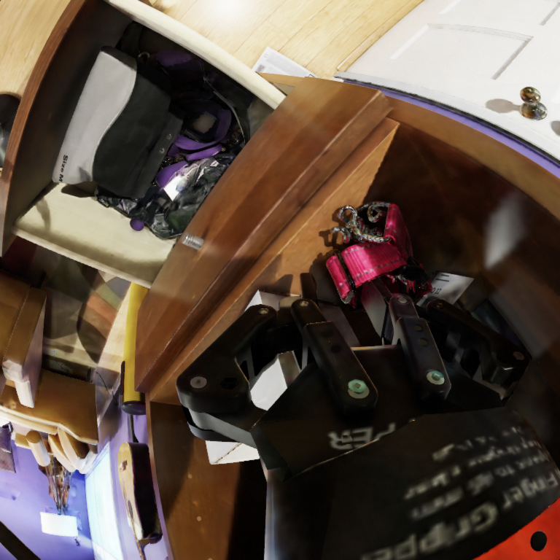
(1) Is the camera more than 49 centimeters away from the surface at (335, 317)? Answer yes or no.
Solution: no
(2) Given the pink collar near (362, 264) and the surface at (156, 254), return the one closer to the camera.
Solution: the pink collar near (362, 264)
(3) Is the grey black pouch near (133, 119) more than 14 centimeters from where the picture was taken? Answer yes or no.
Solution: yes
